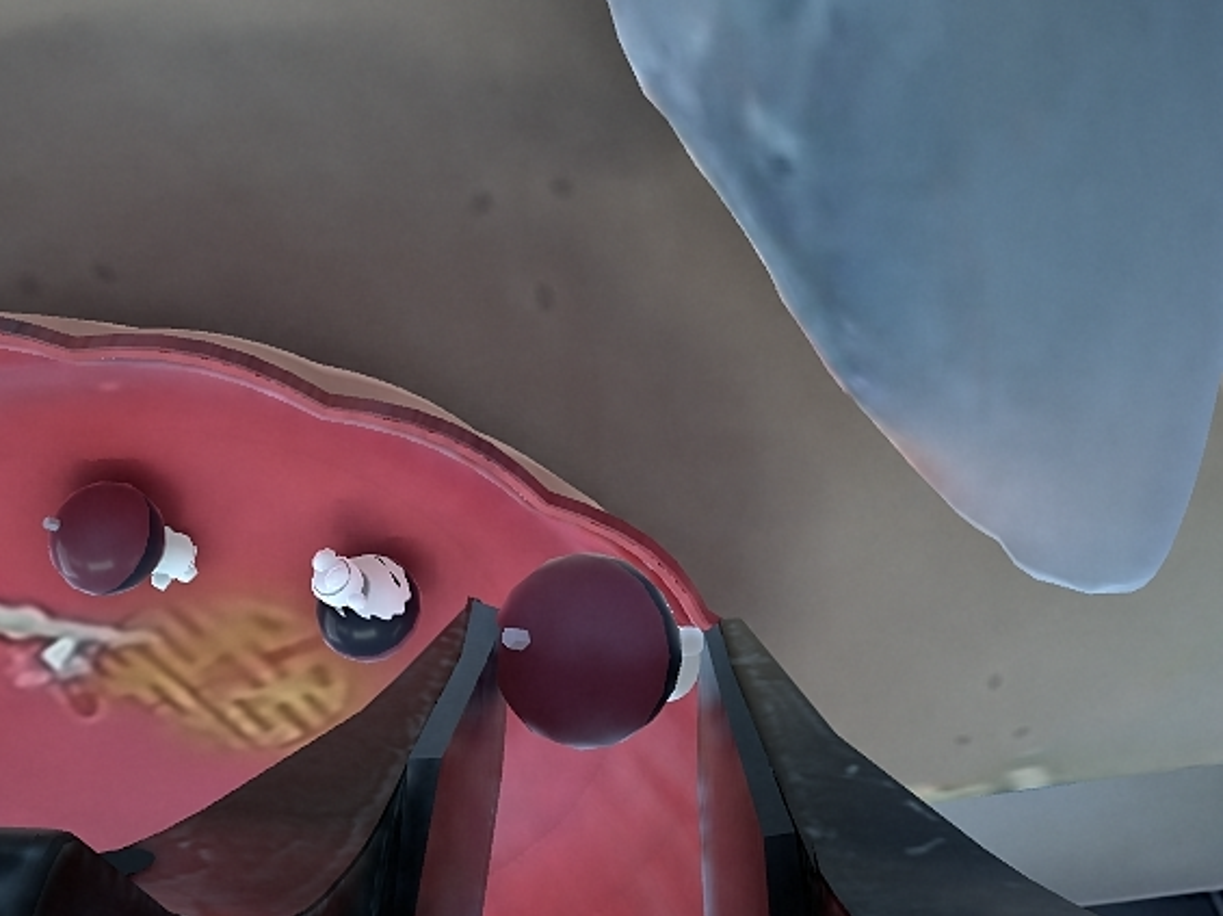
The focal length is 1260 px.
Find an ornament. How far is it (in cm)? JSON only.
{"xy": [585, 672], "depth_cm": 12.8}
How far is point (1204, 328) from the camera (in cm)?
14.4
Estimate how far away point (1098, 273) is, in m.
0.14
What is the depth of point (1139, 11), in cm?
11.6
